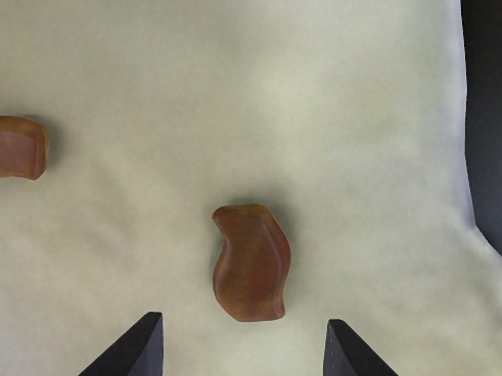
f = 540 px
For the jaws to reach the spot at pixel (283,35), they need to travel 1 centimetre right, 6 centimetres up and 2 centimetres forward.
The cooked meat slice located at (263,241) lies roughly 2 centimetres from the fingertips.
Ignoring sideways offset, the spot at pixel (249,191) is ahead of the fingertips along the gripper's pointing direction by 2 centimetres.
